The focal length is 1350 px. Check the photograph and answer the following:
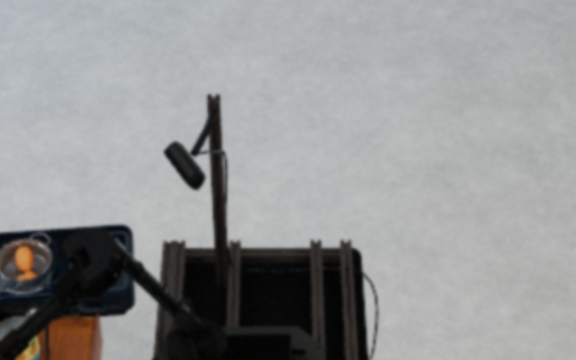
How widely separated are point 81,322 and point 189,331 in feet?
0.97

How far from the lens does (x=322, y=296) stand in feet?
7.68

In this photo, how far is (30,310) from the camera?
7.513 ft

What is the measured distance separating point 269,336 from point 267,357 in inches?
1.68

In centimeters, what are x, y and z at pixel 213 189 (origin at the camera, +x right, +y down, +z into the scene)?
(-12.3, 1.6, 224.0)

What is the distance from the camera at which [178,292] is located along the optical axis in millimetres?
2347

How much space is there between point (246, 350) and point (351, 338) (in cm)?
20.9

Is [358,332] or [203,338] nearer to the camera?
[203,338]

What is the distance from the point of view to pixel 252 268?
8.020 feet

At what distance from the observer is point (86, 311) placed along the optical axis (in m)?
2.28

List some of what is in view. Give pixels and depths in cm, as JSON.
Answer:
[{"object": "metal pot", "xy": [7, 271], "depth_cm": 232.3}]

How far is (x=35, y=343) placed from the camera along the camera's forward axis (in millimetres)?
2227

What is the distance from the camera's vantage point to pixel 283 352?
2.16 meters

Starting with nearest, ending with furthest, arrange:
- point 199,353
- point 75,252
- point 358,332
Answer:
point 75,252, point 199,353, point 358,332

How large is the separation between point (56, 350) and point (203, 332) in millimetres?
316

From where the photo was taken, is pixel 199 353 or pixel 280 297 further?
pixel 280 297

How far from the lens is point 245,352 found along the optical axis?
7.094 feet

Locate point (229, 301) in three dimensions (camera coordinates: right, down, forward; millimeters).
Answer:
(-101, 210, 2332)
